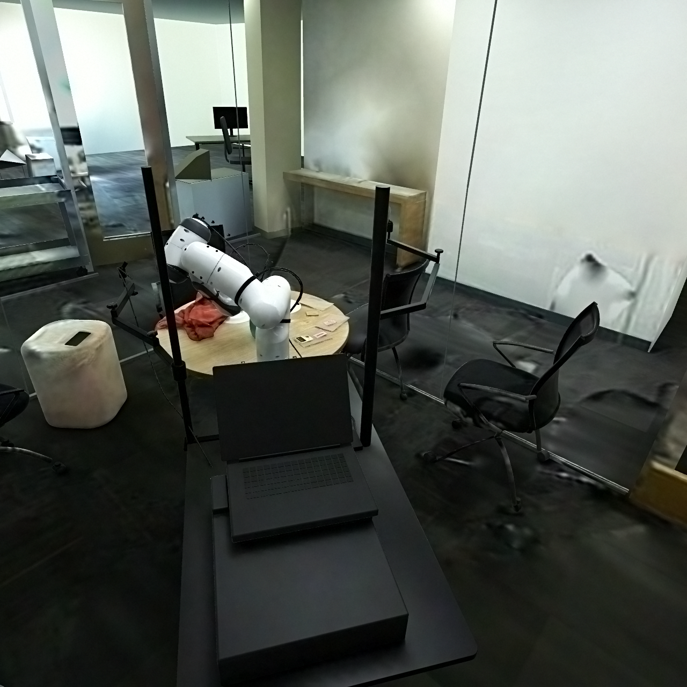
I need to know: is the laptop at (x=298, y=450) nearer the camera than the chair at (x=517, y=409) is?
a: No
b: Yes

b

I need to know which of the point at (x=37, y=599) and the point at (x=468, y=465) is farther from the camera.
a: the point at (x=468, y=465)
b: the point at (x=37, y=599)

a

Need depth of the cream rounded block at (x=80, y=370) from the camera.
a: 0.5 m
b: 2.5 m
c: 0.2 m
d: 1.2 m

b

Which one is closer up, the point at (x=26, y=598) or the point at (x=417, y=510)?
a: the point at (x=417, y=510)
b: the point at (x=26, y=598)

b

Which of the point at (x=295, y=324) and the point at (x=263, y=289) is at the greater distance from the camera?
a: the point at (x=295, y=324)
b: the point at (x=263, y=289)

a

